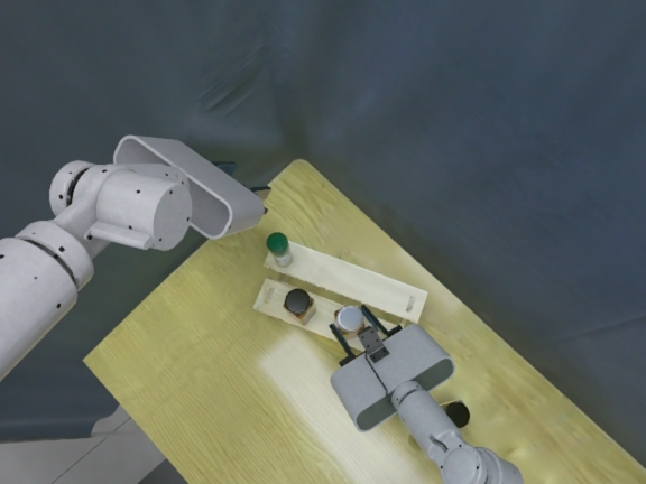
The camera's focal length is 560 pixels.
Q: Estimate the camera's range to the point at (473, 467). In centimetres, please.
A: 64.4
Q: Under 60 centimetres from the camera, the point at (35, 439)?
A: no
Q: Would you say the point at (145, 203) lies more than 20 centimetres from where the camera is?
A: yes
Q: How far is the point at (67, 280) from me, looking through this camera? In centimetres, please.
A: 42.0
